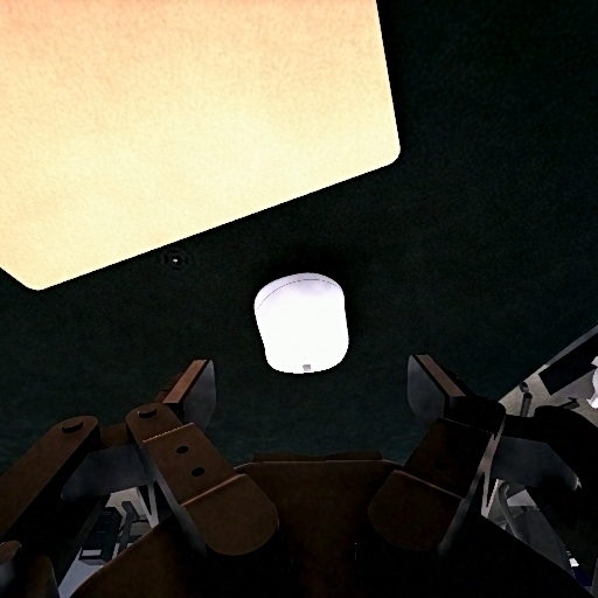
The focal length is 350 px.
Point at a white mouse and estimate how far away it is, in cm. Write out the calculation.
Position in the image: (287, 319)
Endpoints: (258, 327), (345, 318)
Span in the image = sqrt((345 - 258)^2 + (327 - 318)^2) = 87 px
Real span ≈ 5.6 cm
Depth = focal length * real span / span in the image = 350 * 5.6 / 87 = 22.5 cm
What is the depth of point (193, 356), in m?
0.28
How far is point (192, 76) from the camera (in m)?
0.13
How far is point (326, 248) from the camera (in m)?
0.20
